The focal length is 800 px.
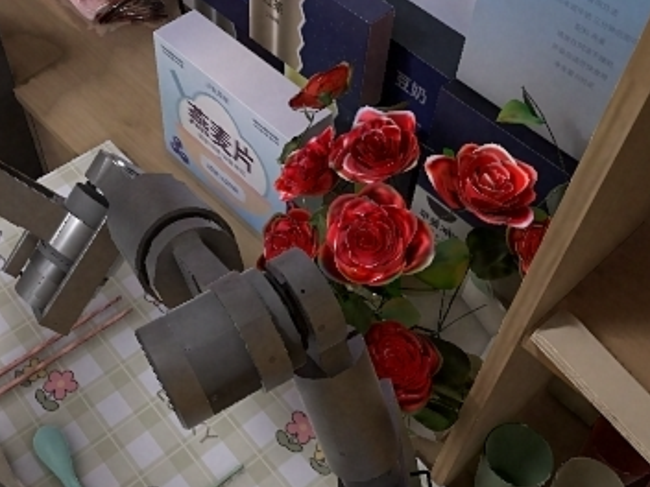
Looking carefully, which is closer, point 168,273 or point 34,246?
point 168,273

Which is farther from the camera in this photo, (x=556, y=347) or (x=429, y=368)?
(x=429, y=368)

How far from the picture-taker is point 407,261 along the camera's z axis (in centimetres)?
69.5

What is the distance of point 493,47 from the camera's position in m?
0.914

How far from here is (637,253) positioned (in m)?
0.711

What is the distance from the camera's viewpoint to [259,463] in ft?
3.089

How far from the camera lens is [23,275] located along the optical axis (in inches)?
26.73

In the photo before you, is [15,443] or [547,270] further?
[15,443]

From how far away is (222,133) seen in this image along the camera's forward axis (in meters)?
1.069

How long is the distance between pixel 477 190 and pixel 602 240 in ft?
0.332

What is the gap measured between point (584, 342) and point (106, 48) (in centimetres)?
101.5

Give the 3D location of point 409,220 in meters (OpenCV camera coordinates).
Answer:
(0.070, -0.020, 0.695)

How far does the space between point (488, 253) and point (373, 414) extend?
39.6 centimetres

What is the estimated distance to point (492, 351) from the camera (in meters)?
0.697

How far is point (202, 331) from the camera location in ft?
1.331

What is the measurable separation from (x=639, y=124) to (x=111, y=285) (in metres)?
0.761

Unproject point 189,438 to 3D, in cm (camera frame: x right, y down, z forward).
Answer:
(-16.1, 23.0, 95.2)
